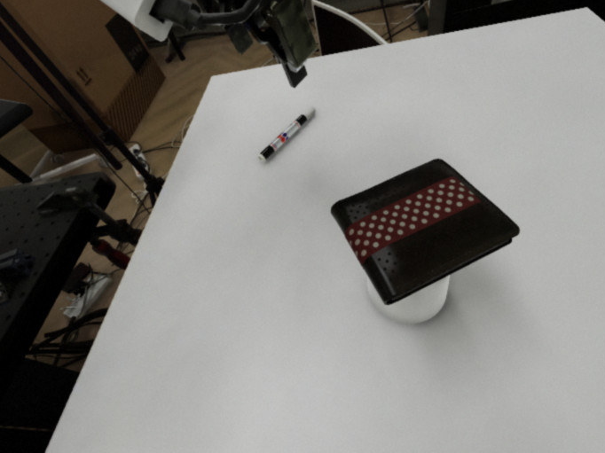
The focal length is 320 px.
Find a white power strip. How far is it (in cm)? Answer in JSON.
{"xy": [96, 294], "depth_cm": 130.5}
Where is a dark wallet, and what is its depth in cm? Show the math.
Pixel: (407, 214)
Edge pixels: (356, 257), (480, 193)
Size in the image = √((480 - 356)² + (257 - 193)²) = 140 px
Physical size ≈ 10.7 cm
Depth = focal length · physical size / size in the image = 320 · 10.7 / 140 = 24.5 cm
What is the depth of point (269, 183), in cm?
50.3
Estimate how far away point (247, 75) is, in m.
0.738
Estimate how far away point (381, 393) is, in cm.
29.9
